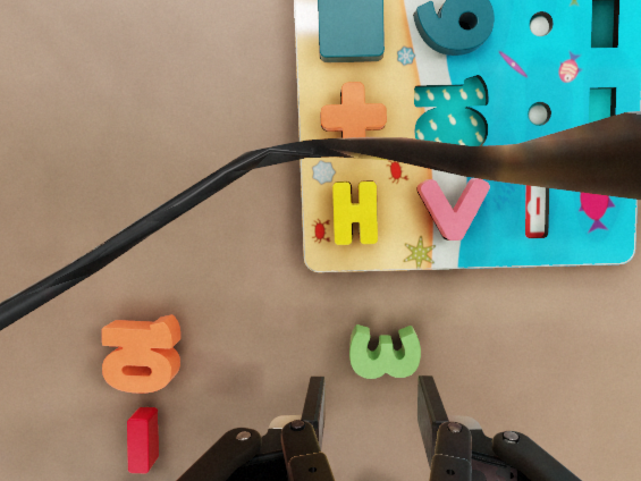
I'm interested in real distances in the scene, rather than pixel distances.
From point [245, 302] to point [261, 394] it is 5.4 cm.
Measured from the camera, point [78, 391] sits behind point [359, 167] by 3.7 cm.
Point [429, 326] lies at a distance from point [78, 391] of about 20.3 cm.
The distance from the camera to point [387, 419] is 24.4 cm.
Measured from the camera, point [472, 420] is 16.6 cm away.
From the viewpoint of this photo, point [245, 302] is 24.0 cm away.
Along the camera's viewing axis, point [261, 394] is 24.7 cm out.
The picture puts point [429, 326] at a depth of 23.5 cm.
